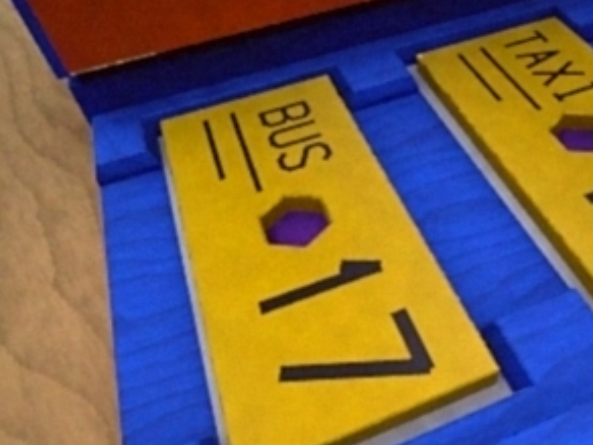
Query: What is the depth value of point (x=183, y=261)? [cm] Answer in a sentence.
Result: Measured from the camera, point (x=183, y=261) is 10.4 cm away.
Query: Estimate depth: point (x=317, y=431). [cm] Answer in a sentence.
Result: The z-distance from the camera to point (x=317, y=431) is 7.5 cm.
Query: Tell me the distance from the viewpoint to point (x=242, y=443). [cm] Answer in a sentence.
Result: Point (x=242, y=443) sits 7.6 cm from the camera.
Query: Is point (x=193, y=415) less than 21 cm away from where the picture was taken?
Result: yep
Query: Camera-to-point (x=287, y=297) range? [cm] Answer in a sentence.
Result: Point (x=287, y=297) appears at a camera distance of 8.9 cm.
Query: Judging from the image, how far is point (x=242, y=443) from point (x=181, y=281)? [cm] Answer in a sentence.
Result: The real-world distance between point (x=242, y=443) and point (x=181, y=281) is approximately 3.3 cm.
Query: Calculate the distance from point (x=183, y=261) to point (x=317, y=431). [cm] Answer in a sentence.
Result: A straight line from point (x=183, y=261) to point (x=317, y=431) would be 4.1 cm long.
